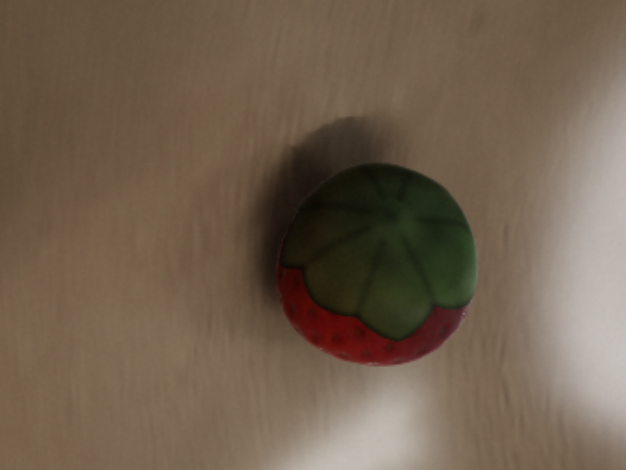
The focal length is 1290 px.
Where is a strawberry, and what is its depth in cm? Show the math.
Pixel: (354, 265)
Edge pixels: (346, 360), (410, 168)
Span in pixels = √((410 - 346)² + (360 - 168)²) = 202 px
True span ≈ 3.2 cm
Distance = focal length × true span / span in pixels = 1290 × 3.2 / 202 = 20.4 cm
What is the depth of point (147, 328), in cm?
19.7
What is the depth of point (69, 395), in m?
0.183
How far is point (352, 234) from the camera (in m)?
0.196
